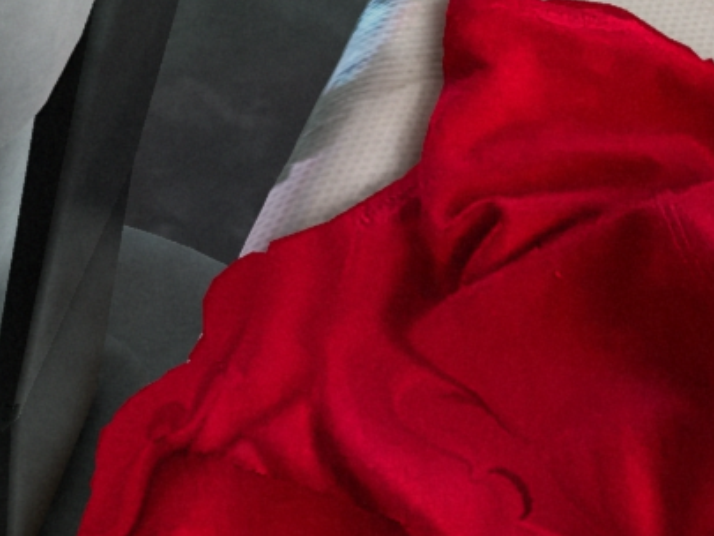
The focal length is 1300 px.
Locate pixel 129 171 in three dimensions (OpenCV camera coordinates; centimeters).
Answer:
(-10.9, -4.6, 62.1)

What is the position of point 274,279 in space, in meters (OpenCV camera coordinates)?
(-0.023, 0.003, 0.360)

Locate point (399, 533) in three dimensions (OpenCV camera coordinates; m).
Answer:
(0.010, 0.064, 0.321)

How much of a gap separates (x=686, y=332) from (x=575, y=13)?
0.125 meters

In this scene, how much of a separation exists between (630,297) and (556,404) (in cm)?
4.3

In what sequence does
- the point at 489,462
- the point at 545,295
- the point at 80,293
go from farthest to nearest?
the point at 80,293 → the point at 545,295 → the point at 489,462

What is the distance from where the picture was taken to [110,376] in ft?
2.757

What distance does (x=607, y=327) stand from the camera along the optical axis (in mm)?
361

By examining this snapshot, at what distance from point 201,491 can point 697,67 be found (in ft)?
0.706

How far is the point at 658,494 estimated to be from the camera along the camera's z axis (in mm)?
331

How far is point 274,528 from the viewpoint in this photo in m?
0.320

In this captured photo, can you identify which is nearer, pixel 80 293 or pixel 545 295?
pixel 545 295

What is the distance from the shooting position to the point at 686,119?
1.346 feet

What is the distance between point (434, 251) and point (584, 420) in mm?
64

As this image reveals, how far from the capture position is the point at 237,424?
33.4 cm

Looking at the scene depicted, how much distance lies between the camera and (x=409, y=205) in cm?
38.1

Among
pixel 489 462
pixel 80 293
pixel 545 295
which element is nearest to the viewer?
pixel 489 462

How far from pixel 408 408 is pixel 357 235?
57 mm

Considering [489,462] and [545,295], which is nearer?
[489,462]

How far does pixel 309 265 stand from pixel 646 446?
0.100 metres

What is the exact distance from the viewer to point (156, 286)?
975 mm

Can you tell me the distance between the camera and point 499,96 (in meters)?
0.408
